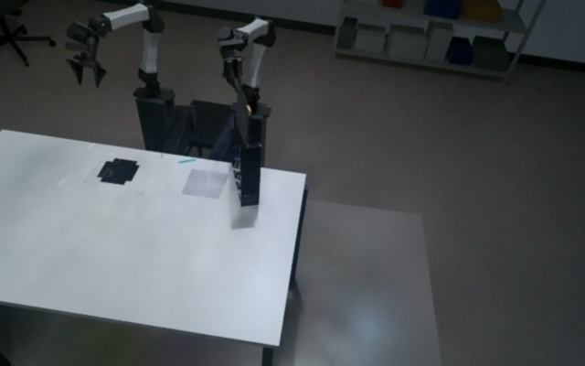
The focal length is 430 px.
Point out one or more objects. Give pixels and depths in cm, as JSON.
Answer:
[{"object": "dark magazine file holder", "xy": [250, 176], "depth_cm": 159.1}]

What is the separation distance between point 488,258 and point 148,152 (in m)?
2.011

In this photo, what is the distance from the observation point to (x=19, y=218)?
5.155ft

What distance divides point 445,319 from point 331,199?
0.984 meters

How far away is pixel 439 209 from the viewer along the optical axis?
282.9 cm

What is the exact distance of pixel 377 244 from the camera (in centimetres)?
257.8

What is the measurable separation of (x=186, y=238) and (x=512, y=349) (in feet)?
5.691

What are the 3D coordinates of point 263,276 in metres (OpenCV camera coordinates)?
(-0.099, 0.321, 1.479)

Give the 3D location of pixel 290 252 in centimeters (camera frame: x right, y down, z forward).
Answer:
(-0.8, 25.0, 156.1)

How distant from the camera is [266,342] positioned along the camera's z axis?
4.315ft

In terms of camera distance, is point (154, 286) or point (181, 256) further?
point (181, 256)

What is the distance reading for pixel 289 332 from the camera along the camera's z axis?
2.143 metres

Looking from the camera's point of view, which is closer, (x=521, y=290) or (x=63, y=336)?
(x=63, y=336)

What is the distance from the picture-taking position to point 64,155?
182.2 cm

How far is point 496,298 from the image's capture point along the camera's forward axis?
7.804 ft

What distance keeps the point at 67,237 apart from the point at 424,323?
1728 mm

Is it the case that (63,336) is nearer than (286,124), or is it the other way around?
(63,336)

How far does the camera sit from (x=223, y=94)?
3559 mm
